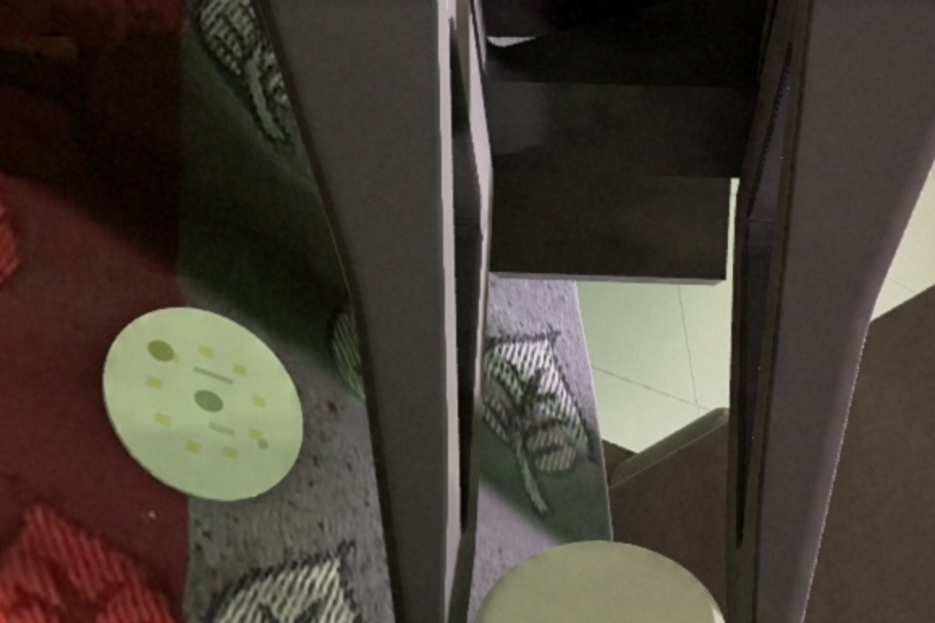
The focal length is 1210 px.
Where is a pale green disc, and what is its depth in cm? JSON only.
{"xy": [198, 394], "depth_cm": 31.8}
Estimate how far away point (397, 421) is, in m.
0.101
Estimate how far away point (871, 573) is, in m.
0.508
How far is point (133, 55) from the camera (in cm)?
35.3
